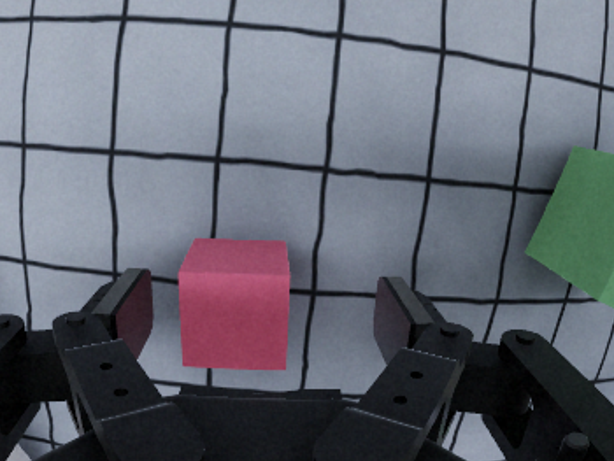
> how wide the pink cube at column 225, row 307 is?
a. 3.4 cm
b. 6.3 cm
a. 3.4 cm
